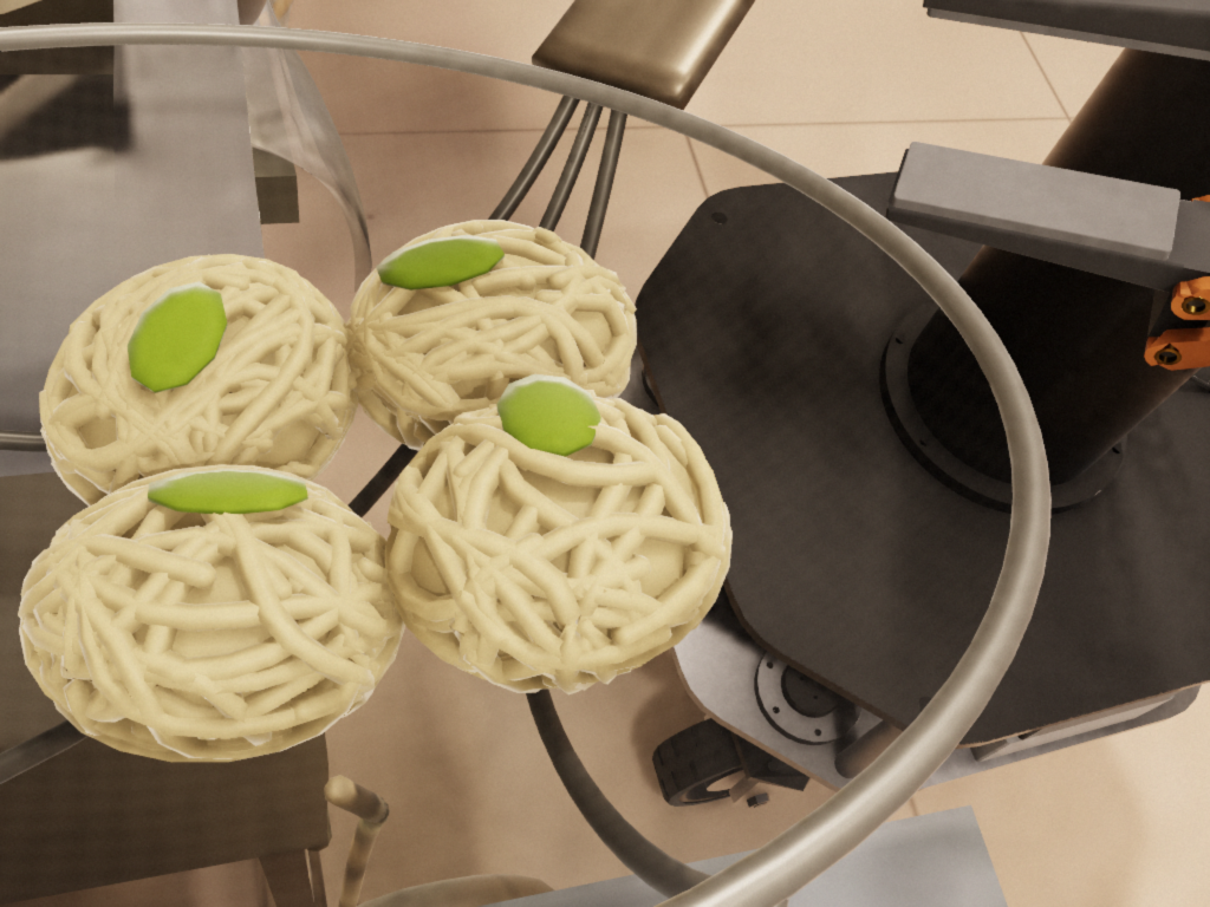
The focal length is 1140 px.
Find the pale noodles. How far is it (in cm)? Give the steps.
Location: (321, 622)
Opposite edges: (22, 651), (386, 578)
Apparent size = √((386 - 22)² + (651 - 578)²) = 371 px
Physical size ≈ 5.1 cm
Distance from the camera = focal length × physical size / apparent size = 1140 × 5.1 / 371 = 15.7 cm
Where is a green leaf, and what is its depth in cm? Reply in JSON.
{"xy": [551, 411], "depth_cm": 16.8}
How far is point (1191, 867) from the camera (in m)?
1.12
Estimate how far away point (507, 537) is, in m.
0.15
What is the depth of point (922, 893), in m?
0.26
